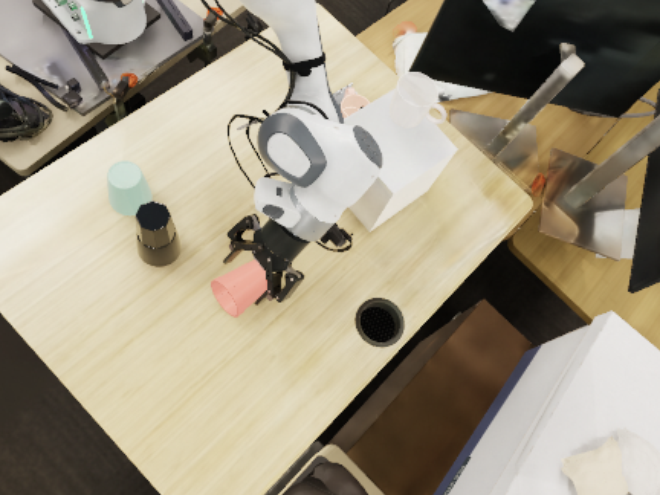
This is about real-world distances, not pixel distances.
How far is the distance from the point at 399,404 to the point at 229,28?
67.45 inches

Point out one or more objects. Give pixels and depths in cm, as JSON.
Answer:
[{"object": "white cup", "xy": [422, 97], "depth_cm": 102.7}, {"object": "black cup", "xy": [155, 219], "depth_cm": 91.2}, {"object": "monitor", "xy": [517, 51], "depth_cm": 116.7}, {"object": "teal cup", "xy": [126, 193], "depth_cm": 98.2}]

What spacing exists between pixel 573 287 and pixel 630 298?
0.15 metres

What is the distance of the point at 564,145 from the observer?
153.0 centimetres

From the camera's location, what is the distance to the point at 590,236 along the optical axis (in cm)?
142.0

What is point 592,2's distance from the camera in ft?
3.46

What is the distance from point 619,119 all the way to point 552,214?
42.1cm

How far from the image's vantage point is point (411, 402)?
1392 mm

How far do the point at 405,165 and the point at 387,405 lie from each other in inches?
25.94

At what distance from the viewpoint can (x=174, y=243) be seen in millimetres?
984

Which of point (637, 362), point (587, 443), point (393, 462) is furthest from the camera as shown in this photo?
point (393, 462)

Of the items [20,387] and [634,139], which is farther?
[20,387]

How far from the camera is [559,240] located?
1411 mm

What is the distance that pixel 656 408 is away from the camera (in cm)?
97.6

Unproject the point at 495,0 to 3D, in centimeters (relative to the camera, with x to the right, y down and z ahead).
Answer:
(30.4, -45.2, 105.5)

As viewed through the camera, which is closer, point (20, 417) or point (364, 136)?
point (364, 136)

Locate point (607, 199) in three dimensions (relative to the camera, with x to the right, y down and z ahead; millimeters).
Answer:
(712, -124, 1473)

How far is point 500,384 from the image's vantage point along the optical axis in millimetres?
1453
